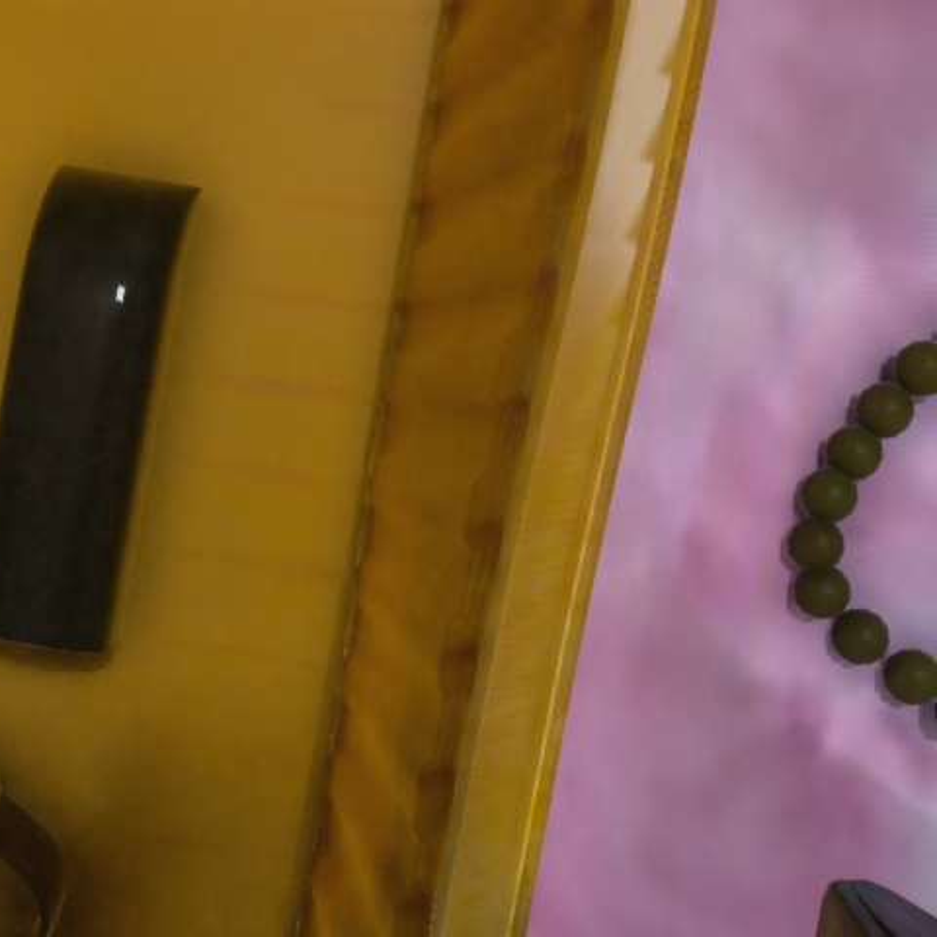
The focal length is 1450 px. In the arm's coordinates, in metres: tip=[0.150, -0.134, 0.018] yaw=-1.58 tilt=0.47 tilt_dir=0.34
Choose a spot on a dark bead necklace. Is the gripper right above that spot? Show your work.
Dark bead necklace: at (842, 448)
Going straight down, the gripper lands at: (389, 737)
Error right in the image ≈ 0.068 m
Error up in the image ≈ 0.035 m
Image right, in the arm's axes = (cos(yaw), sin(yaw)) = (cos(-1.58), sin(-1.58)) = (-0.009, -1.000)
Image up, in the arm's axes = (-sin(yaw), cos(yaw)) = (1.000, -0.009)
Move = error right * image right + error up * image up = 0.068 * (-0.009, -1.000) + 0.035 * (1.000, -0.009) = (0.034, -0.068) m
Goal = tip + move = (0.150, -0.134) + (0.034, -0.068) = (0.184, -0.202) m
Length of the move = sqrt(0.034^2 + (-0.068)^2) = 0.076 m
Lined up (within 0.02 m)? 0.076 >= 0.02, so no
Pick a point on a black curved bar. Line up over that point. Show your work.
Black curved bar: at (116, 260)
Going straight down, the gripper lands at: (389, 737)
Error right in the image ≈ -0.037 m
Error up in the image ≈ 0.066 m
Image right, in the arm's axes = (cos(yaw), sin(yaw)) = (cos(-1.58), sin(-1.58)) = (-0.009, -1.000)
Image up, in the arm's axes = (-sin(yaw), cos(yaw)) = (1.000, -0.009)
Move = error right * image right + error up * image up = -0.037 * (-0.009, -1.000) + 0.066 * (1.000, -0.009) = (0.066, 0.036) m
Goal = tip + move = (0.150, -0.134) + (0.066, 0.036) = (0.216, -0.098) m
Length of the move = sqrt(0.066^2 + 0.036^2) = 0.075 m
Lined up already (within 0.02 m)? 0.075 >= 0.02, so no
